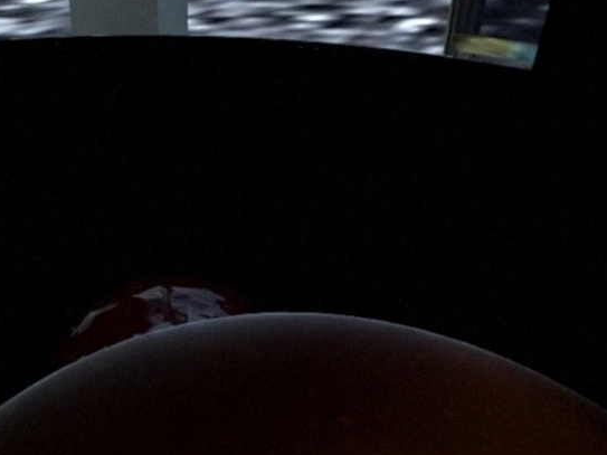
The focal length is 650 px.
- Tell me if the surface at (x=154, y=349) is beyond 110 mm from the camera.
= No.
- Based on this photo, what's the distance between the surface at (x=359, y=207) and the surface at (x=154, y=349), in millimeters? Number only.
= 71
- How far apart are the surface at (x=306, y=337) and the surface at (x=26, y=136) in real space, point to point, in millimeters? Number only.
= 74
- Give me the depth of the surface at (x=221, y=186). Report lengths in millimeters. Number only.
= 119
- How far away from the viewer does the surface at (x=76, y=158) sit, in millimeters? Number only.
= 111
